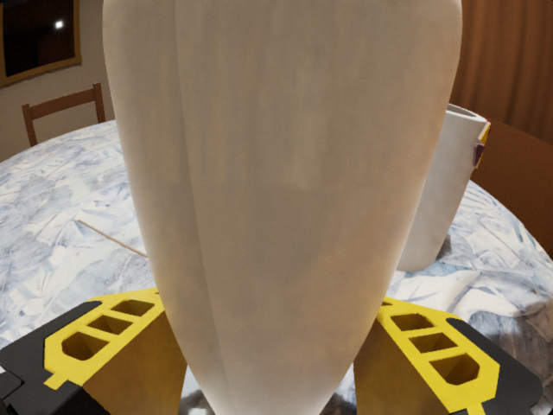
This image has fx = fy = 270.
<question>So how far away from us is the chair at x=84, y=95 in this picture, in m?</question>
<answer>0.891 meters</answer>
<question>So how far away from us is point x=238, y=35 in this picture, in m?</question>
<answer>0.016 meters</answer>
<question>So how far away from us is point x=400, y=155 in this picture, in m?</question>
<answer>0.024 meters</answer>
